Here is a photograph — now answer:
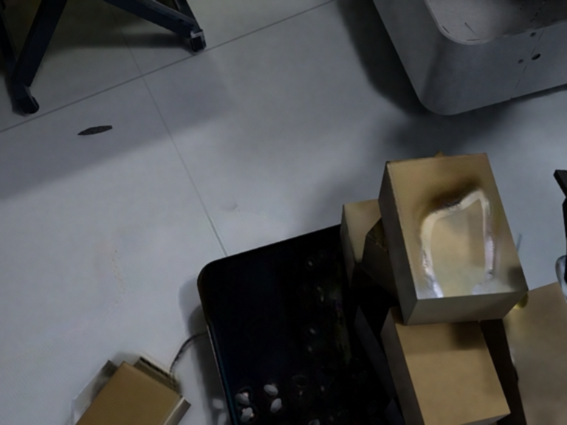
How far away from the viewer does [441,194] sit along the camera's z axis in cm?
65.9

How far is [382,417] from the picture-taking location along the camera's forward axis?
2.836 ft

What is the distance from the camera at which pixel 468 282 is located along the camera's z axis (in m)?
0.618

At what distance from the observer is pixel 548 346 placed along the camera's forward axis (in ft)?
2.259

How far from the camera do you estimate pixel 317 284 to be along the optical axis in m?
0.947

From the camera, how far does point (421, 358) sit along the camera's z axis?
2.233 ft

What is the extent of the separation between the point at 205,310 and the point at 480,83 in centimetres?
57.5

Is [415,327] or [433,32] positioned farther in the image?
[433,32]

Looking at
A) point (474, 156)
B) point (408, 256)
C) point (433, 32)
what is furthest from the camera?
point (433, 32)

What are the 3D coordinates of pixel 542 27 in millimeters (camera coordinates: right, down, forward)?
(388, -277, 976)

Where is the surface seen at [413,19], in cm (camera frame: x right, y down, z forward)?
(21.4, -31.7, 107.0)

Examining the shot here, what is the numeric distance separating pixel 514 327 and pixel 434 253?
147 millimetres

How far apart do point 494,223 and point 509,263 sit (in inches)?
1.69

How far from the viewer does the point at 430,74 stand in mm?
1071

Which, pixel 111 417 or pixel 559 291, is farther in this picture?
pixel 111 417

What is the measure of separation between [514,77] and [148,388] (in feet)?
2.506

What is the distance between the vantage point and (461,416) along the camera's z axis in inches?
25.77
